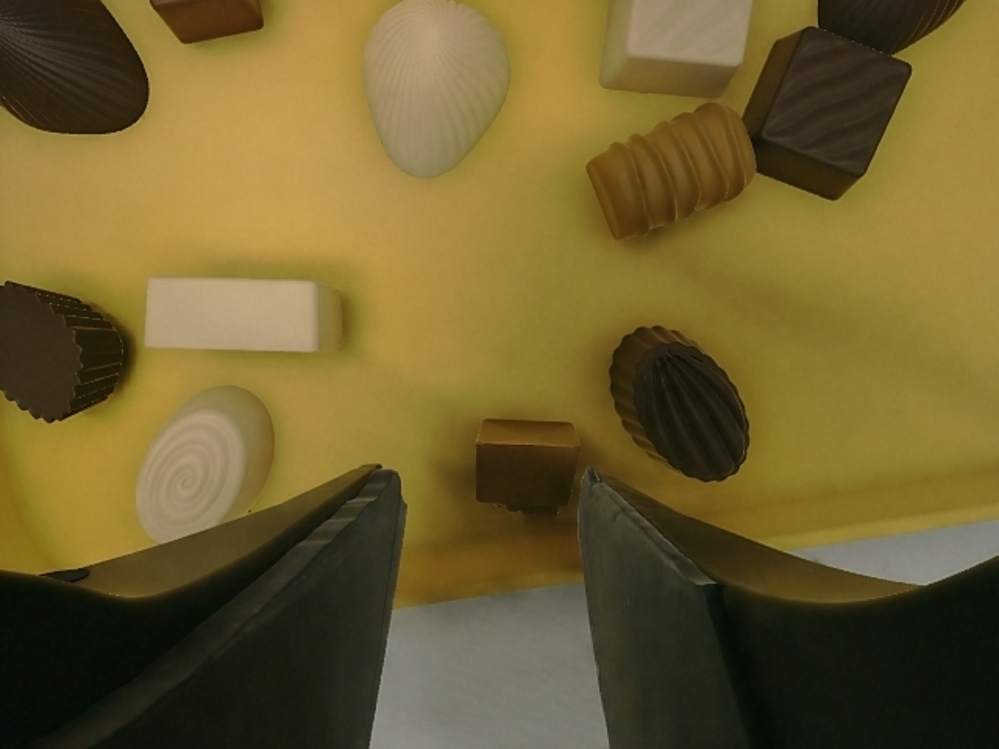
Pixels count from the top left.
With the gripper as reference, the white pointed chocolate at (426, 97) sits to the left.
Taken left-right from the claw, the dark square chocolate at (823, 78) is located 0.07 m right.
With respect to the fingers, the dark oval chocolate at (645, 367) is located on the right.
Along the gripper's pointing direction, the dark oval chocolate at (645, 367) lies ahead of the fingertips by 0.02 m.
